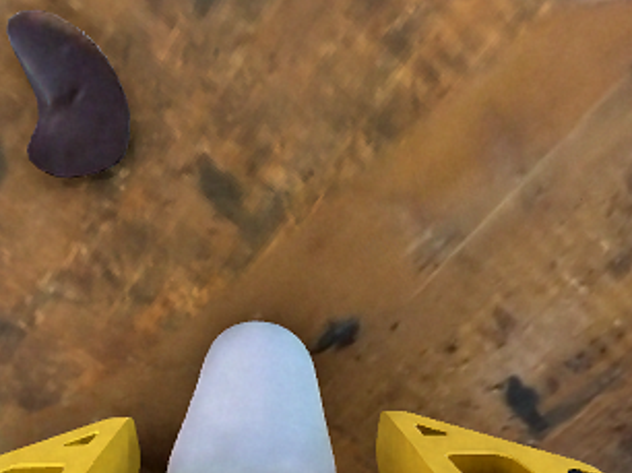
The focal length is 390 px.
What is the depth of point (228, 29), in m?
0.081
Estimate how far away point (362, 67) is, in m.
0.083
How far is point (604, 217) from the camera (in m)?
0.095
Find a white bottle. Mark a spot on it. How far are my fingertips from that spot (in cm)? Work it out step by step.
Where the fingertips would meet: at (257, 428), depth: about 8.9 cm
White bottle: at (253, 445), depth: about 6.6 cm
Ahead = object depth - fingertip depth = 6.6 - 8.9 = -2.3 cm
Right of the fingertips: about -0.1 cm
Down from the fingertips: about -0.5 cm
Distance = sqrt(ahead^2 + right^2 + down^2) = sqrt((-2.3)^2 + (-0.1)^2 + (-0.5)^2) = 2.4 cm
